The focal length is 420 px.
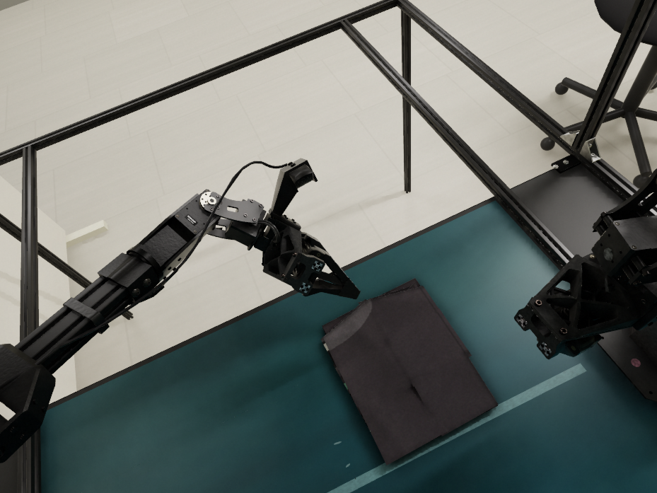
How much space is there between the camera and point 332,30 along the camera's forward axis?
3.616 feet

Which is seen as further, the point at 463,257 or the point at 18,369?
the point at 463,257

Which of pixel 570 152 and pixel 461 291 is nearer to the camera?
pixel 461 291

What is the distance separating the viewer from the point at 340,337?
629mm

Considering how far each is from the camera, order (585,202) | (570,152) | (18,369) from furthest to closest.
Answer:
(570,152) > (585,202) > (18,369)

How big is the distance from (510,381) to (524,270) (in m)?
0.178

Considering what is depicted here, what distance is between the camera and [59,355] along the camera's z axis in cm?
39.2

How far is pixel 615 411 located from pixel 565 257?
219 mm

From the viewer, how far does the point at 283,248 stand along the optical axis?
52.6cm

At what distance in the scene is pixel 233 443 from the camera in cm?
58.9

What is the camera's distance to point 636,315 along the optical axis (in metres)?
0.337

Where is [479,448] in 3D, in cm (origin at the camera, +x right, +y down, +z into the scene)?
(19.2, 25.6, 53.7)

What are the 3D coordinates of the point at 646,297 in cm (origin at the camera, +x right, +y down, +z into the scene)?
(24.4, 3.9, 32.5)

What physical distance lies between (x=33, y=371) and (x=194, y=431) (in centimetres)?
29.8

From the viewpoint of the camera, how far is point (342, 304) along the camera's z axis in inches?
26.68

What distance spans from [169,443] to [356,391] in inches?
10.91

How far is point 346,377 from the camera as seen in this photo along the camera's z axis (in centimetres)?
59.7

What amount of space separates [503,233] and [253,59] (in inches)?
30.14

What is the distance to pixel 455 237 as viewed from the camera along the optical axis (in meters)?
0.711

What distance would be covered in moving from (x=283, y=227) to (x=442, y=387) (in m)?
0.298

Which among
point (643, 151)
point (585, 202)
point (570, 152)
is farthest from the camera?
point (643, 151)

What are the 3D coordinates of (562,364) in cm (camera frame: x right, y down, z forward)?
(31.8, 16.1, 57.5)

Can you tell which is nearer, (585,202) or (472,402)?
(472,402)
